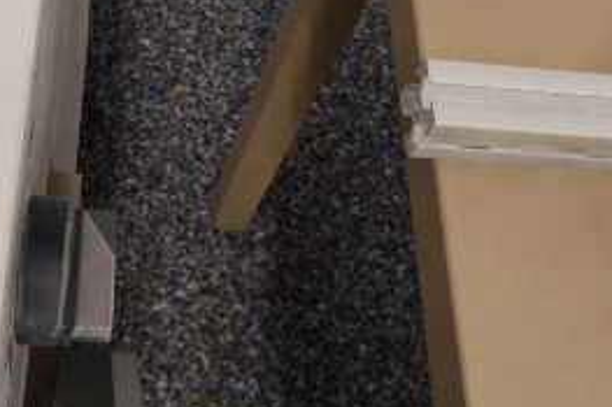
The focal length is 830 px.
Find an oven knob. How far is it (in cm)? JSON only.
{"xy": [84, 294], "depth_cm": 19.0}
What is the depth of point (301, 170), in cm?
77.0
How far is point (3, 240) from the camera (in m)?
0.158
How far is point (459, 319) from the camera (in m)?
0.206
